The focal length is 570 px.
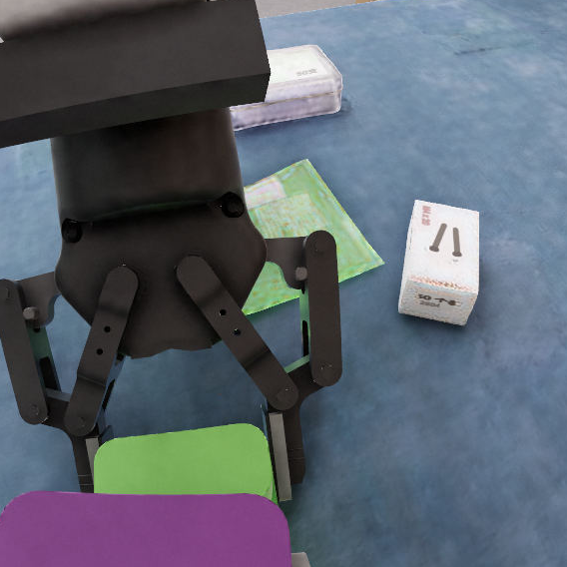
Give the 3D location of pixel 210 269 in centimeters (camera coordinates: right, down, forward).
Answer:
(-2.6, -0.5, 20.3)

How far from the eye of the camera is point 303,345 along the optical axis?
23.4 cm

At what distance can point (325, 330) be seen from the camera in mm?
215

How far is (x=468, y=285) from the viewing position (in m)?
0.270

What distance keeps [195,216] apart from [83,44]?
0.083 m

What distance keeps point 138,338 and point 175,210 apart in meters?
0.051

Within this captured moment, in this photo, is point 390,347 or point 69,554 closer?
point 69,554

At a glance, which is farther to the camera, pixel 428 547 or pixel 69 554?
pixel 428 547

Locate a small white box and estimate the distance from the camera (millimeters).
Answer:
(454, 271), 275 millimeters

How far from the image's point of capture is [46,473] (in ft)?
0.776

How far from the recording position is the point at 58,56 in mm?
141

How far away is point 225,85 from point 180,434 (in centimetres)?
11.7

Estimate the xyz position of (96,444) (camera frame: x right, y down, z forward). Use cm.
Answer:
(-7.1, 6.4, 20.5)

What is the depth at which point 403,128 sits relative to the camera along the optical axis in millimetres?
395

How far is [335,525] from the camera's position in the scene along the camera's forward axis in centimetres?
22.7

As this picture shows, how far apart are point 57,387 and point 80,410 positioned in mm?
25

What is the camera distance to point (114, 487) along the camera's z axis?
177mm

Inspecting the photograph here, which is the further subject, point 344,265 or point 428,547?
point 344,265
